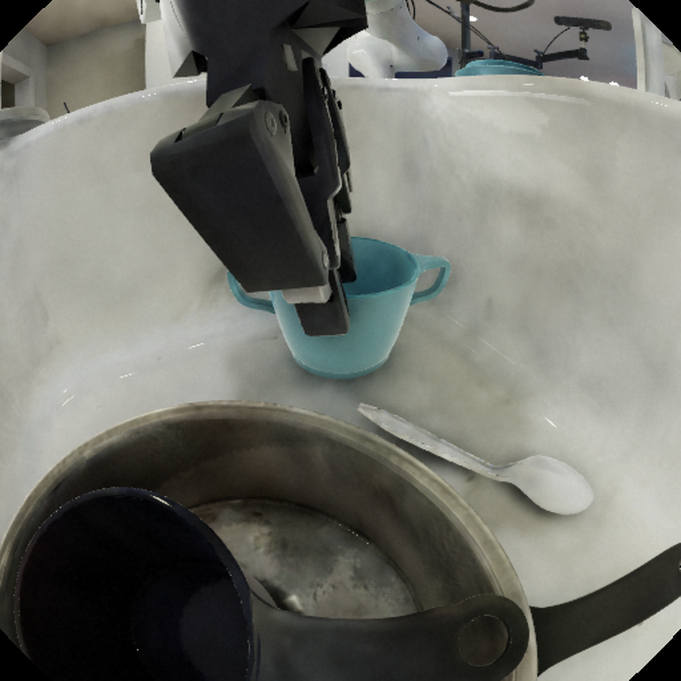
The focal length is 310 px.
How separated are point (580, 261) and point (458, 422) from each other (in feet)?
0.379

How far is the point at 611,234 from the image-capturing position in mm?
106

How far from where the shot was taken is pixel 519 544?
0.102 m

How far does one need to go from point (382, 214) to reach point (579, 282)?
0.535 ft

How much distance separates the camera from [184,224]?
18.5cm

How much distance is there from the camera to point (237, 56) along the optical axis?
0.054 meters

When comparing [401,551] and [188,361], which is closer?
[401,551]

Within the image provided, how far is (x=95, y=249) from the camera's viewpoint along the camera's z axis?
16.0 cm

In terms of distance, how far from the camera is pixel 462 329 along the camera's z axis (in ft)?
0.716

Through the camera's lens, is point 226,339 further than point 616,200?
Yes

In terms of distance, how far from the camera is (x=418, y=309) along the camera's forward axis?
0.827 feet

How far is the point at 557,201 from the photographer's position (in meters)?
0.128

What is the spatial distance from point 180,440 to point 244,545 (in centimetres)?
5.3

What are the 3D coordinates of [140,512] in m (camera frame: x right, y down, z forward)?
(-0.061, 0.053, 0.070)

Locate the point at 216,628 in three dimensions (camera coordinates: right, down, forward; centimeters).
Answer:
(-4.7, 11.0, 7.3)

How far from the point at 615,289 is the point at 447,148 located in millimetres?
148

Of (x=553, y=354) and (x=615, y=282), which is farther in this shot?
(x=553, y=354)
